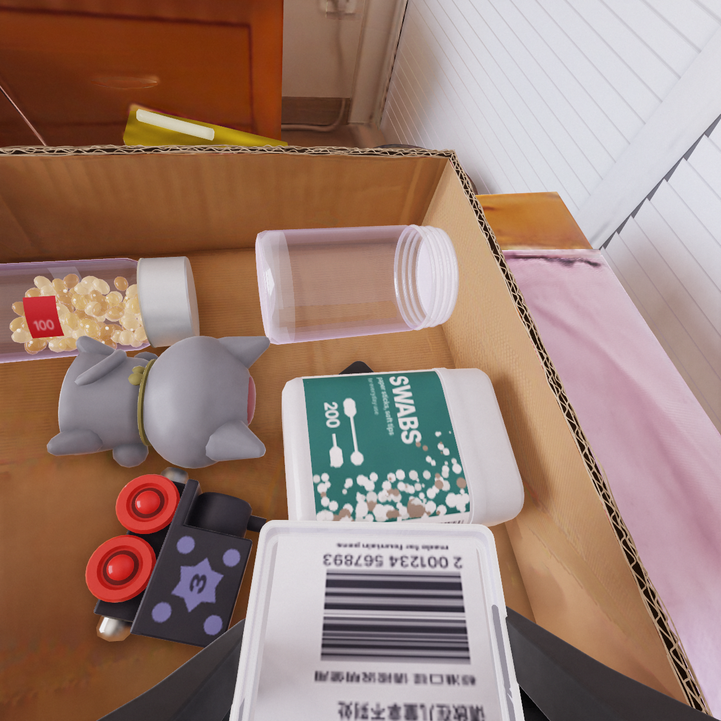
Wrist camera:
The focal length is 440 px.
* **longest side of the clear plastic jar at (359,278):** 9.2 cm
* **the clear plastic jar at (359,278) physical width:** 5.1 cm
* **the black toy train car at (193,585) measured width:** 4.7 cm
